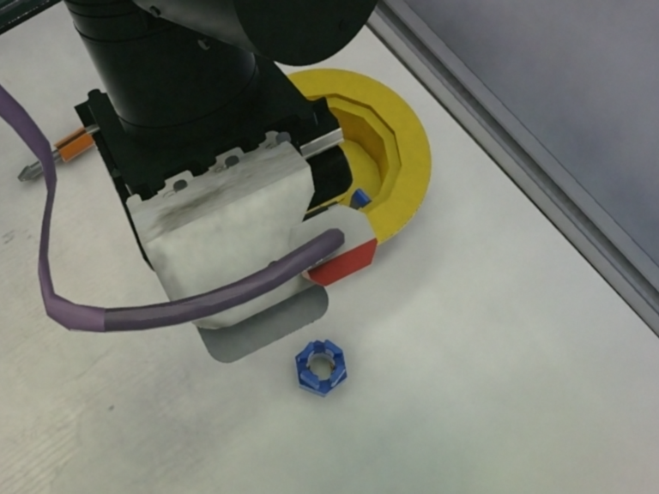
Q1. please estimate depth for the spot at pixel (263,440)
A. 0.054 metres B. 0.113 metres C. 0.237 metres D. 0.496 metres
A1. D

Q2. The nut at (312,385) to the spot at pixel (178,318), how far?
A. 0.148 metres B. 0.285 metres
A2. B

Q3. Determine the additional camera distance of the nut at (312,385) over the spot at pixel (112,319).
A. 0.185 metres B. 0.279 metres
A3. B

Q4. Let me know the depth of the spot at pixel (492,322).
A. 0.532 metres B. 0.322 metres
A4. A

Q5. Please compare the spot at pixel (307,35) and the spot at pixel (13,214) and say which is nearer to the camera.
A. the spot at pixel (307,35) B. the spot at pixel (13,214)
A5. A

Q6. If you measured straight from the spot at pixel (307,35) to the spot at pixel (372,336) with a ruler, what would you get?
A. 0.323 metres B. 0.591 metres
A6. A

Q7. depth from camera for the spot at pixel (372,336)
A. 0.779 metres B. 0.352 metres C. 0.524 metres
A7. C

